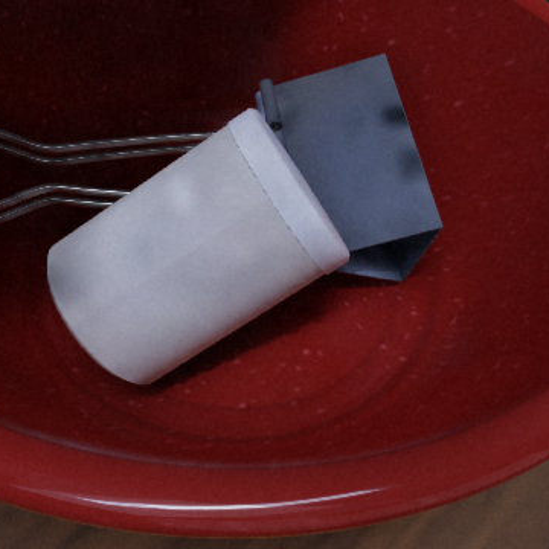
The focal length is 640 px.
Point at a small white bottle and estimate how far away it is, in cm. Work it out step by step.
Pixel: (141, 273)
Edges: (71, 332), (271, 202)
Apparent size = √((271 − 71)² + (332 − 202)²) = 239 px
Actual size ≈ 4.1 cm
Depth = focal length × actual size / apparent size = 640 × 4.1 / 239 = 11.0 cm
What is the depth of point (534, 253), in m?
0.133
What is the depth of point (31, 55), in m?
0.154
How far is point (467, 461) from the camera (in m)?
0.070
